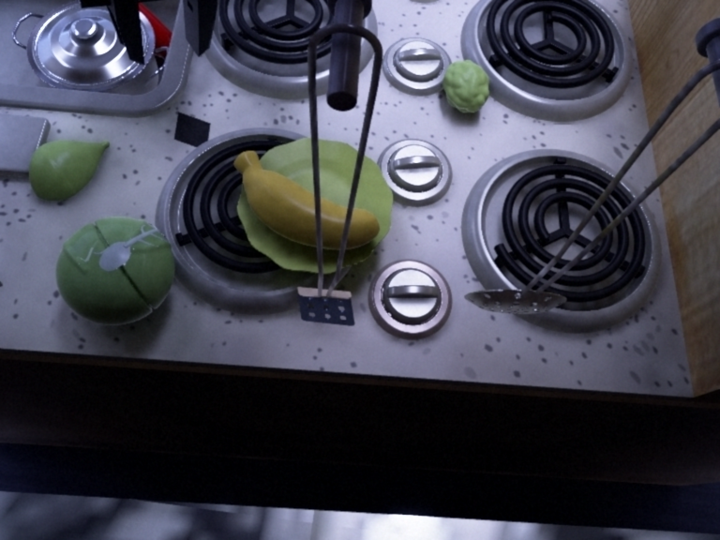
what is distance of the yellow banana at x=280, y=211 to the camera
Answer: 35.0cm
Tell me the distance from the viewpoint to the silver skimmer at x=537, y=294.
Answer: 27.8cm
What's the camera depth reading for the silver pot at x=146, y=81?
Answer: 46.8cm
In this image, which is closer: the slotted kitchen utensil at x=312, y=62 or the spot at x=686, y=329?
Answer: the slotted kitchen utensil at x=312, y=62
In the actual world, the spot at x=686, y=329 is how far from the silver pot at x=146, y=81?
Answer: 43.3cm
